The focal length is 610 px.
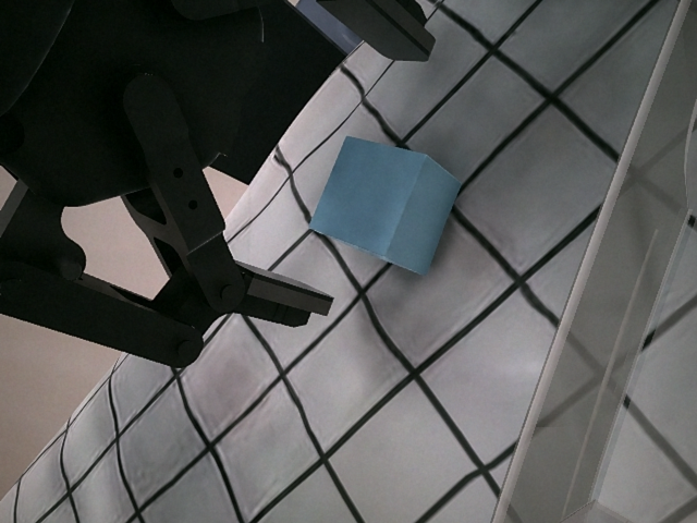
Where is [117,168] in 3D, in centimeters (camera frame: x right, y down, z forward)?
(-5.4, -2.2, 14.1)

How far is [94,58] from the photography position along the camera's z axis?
0.432 ft

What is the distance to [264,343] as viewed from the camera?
251 millimetres

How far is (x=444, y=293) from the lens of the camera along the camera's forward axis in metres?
0.209

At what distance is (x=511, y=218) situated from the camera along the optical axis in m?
0.201

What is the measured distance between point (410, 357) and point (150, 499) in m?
0.140

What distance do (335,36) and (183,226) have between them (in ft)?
2.308

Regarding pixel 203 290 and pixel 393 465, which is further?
pixel 393 465

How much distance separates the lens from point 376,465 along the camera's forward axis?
0.211 metres

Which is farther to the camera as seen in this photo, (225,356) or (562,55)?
(225,356)

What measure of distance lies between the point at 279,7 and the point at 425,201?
30.2 cm

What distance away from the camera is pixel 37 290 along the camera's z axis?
5.34 inches

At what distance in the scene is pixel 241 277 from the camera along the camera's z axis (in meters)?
0.172

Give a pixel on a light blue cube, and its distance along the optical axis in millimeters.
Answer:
[374, 187], 199 millimeters

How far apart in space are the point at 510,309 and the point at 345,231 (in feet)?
0.196

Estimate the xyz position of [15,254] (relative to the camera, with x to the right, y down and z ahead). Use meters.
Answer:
(-0.076, -0.002, 0.138)

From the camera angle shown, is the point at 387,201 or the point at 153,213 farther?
the point at 387,201

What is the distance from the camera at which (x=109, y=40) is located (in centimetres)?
13.3
